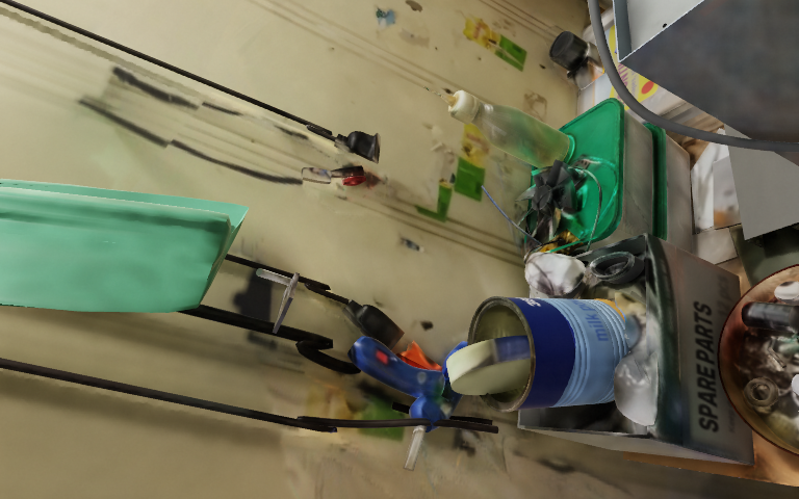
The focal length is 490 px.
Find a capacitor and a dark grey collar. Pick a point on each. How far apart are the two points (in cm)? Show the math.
Capacitor: at (757, 319), depth ≈ 44.0 cm
Dark grey collar: at (632, 268), depth ≈ 49.1 cm
Gap across the image ≈ 9.9 cm
Depth gap = 49.1 - 44.0 = 5.1 cm
Straight-line distance = √(gap across the image² + depth gap²) = √(9.9² + 5.1²) = 11.1 cm
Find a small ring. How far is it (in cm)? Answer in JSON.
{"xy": [749, 388], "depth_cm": 44.3}
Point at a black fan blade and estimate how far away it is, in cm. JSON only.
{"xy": [550, 184], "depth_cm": 60.4}
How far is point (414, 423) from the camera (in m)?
0.462
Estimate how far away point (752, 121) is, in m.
0.333
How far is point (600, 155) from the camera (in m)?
0.569
